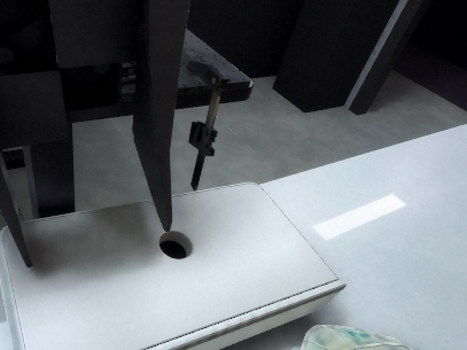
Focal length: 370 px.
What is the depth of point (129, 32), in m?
0.18
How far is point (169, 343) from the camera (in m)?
0.17
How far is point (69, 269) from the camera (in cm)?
19.1
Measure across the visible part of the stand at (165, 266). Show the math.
Physical size: about 17.7 cm
Edge pixels: (9, 329), (288, 218)
Apparent size = sqrt((288 - 9)^2 + (329 - 218)^2) = 300 px
